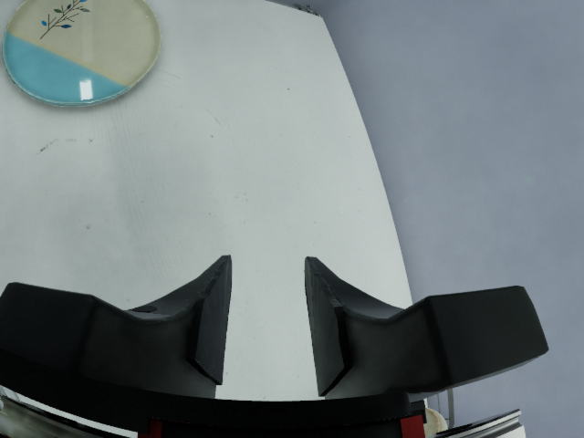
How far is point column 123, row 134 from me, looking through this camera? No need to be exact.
Roughly 11in from the viewpoint.

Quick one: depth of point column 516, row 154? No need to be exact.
Depth: 16in.

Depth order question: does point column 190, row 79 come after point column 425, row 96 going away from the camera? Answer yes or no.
No

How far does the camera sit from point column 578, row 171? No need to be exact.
Around 13in.

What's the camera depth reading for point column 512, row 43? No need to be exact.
Depth: 14in.

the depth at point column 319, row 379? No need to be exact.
The depth is 4in.

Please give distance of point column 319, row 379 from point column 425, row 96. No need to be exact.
Approximately 22in.

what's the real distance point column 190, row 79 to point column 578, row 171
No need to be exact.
Just about 25in.

